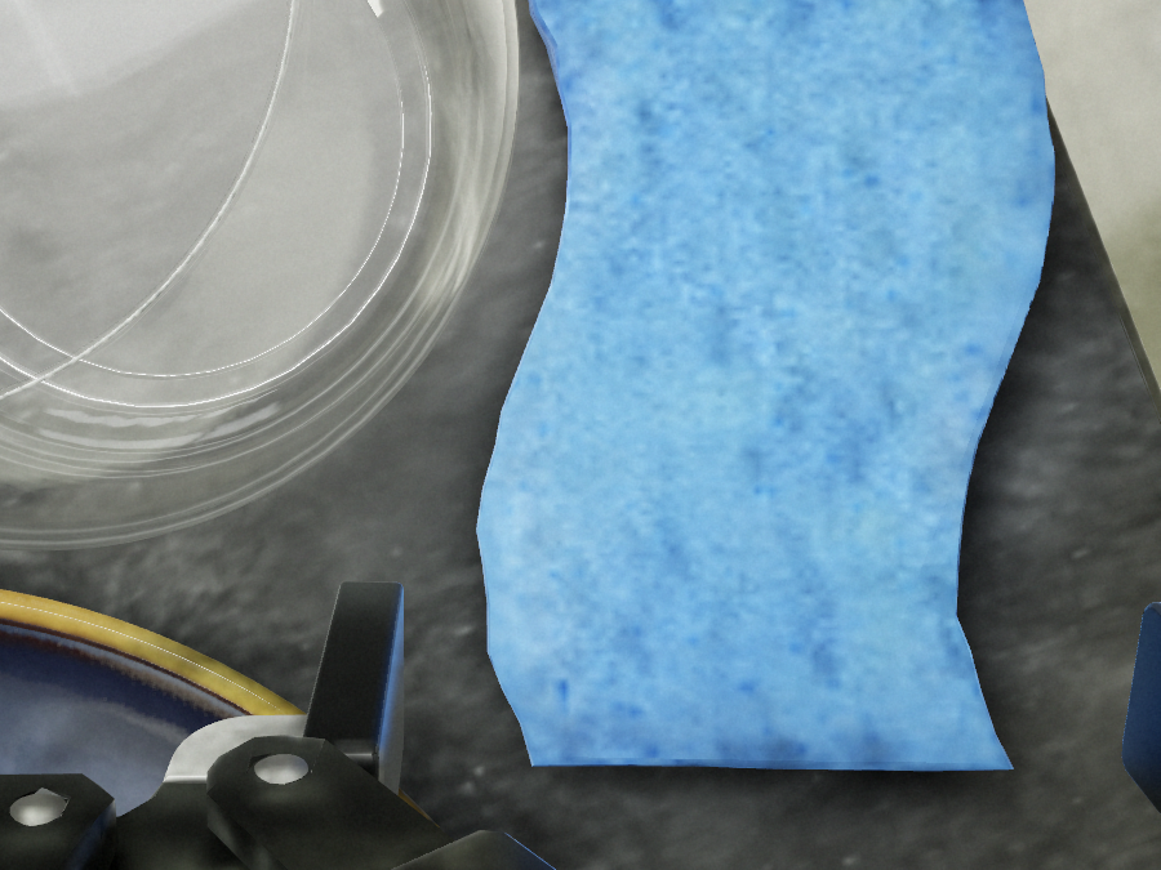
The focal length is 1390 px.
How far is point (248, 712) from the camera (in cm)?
20.1
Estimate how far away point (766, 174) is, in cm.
19.8
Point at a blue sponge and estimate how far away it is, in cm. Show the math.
Location: (719, 589)
Edge pixels: (527, 341), (1003, 375)
Span in pixels = √((1003 - 527)² + (375 - 341)²) = 477 px
Physical span ≈ 6.7 cm
Distance from the camera = focal length × physical span / span in pixels = 1390 × 6.7 / 477 = 19.5 cm
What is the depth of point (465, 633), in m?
0.23
